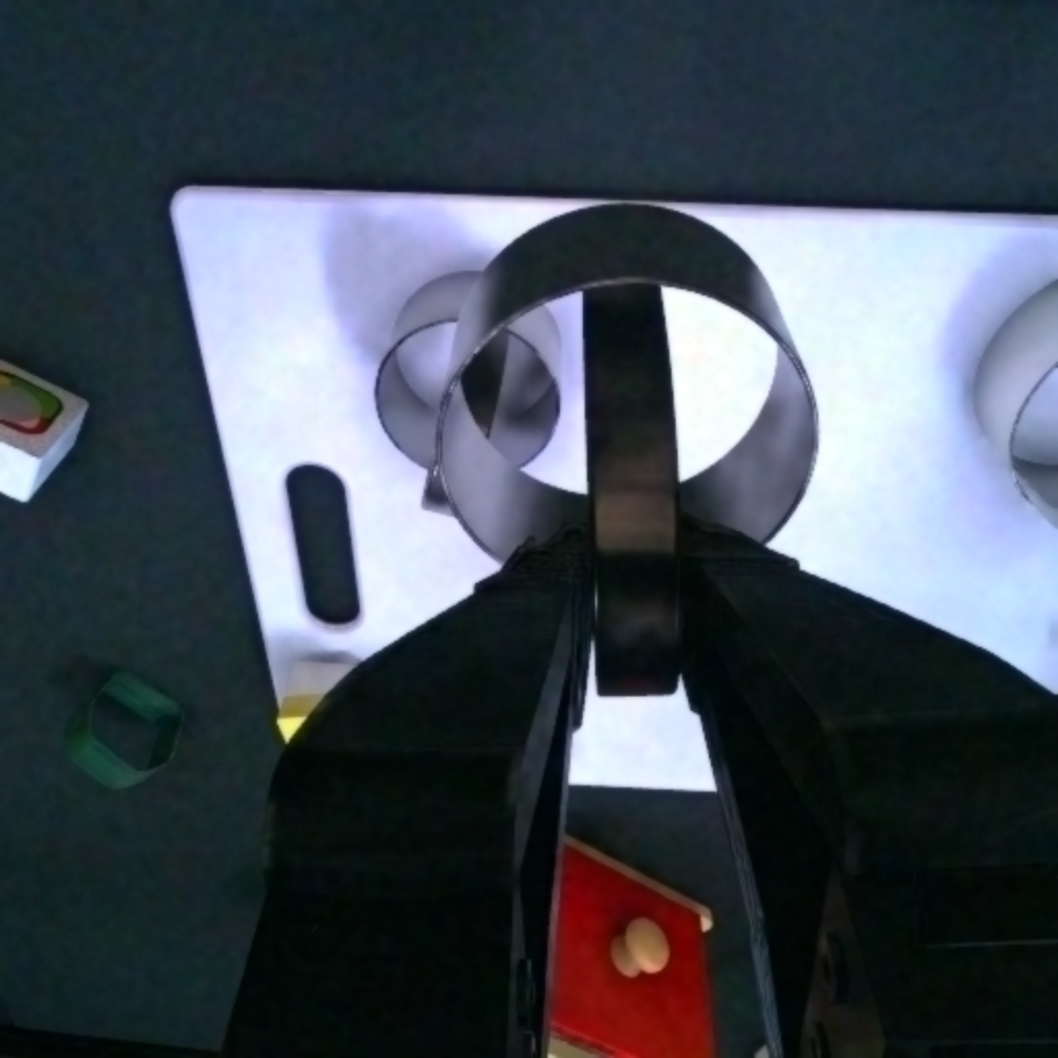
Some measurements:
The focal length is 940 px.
To fit around the seaweed band, the fingers should spread 4.6 cm.
When the seaweed band and the biscuit cutter at (625, 294) are compared by camera distance, the farther is the seaweed band.
The biscuit cutter at (625, 294) lies at a distance from the seaweed band at (114, 778) of about 35.6 cm.
